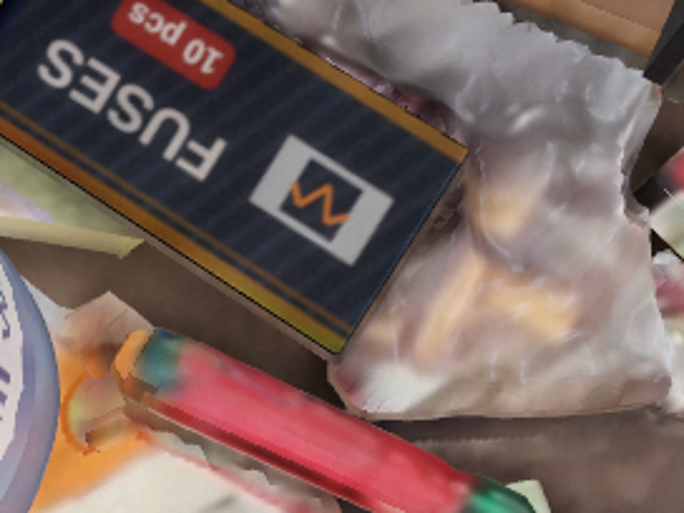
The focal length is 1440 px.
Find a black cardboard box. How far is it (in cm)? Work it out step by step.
Pixel: (96, 96)
Edges: (2, 0), (408, 261)
Apparent span = √((408 - 2)² + (261 - 0)²) = 483 px
Physical span ≈ 10.2 cm
Distance = focal length · physical span / apparent span = 1440 · 10.2 / 483 = 30.4 cm
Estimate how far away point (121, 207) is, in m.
0.289
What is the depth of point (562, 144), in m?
0.292
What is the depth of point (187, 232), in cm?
28.5
